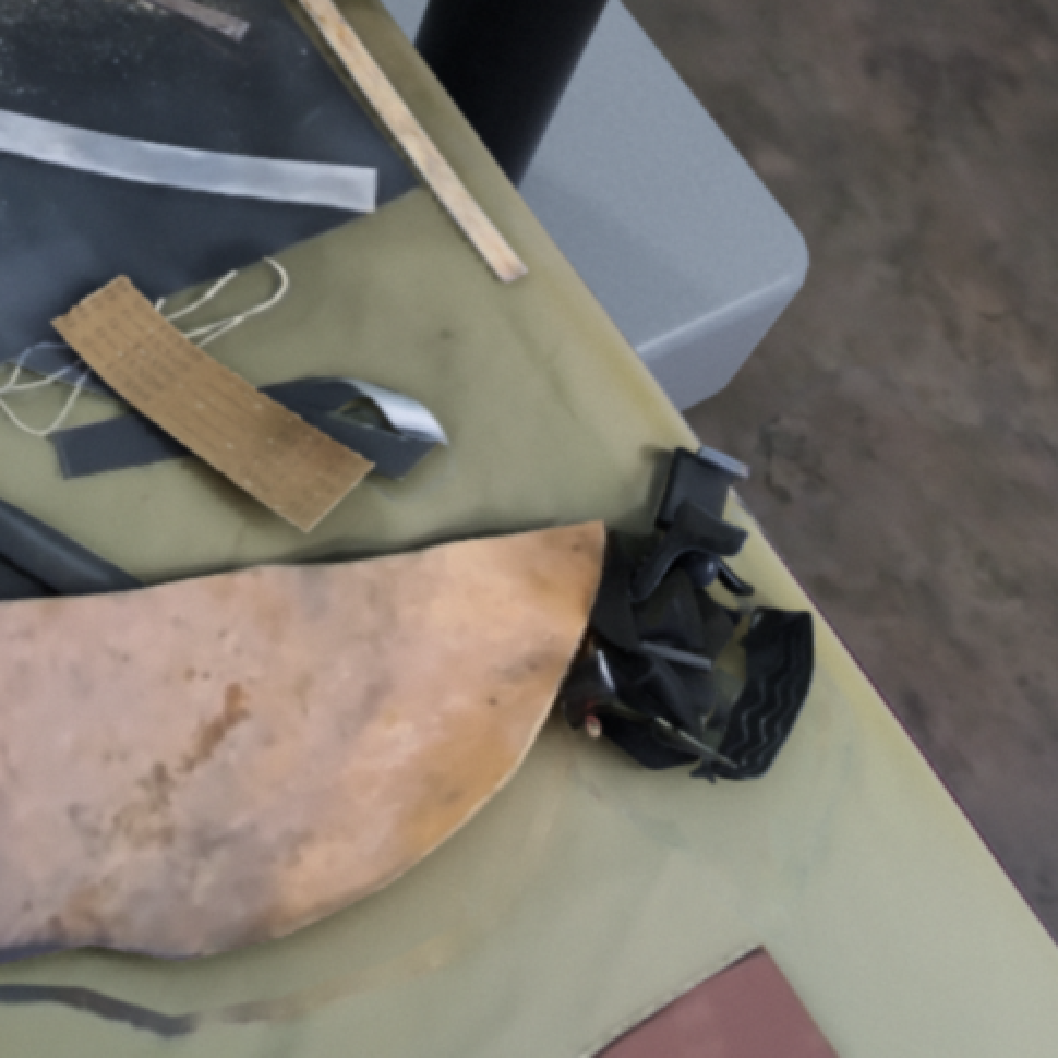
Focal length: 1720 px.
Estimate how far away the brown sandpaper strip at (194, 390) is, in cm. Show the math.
True span ≈ 19.8 cm
Edges: (78, 303), (340, 500)
Span in the image = √((340 - 78)² + (500 - 303)²) = 328 px
Depth = focal length · true span / span in the image = 1720 · 19.8 / 328 = 103.8 cm
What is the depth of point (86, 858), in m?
0.860
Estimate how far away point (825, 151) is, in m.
1.984
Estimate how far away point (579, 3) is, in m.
1.266
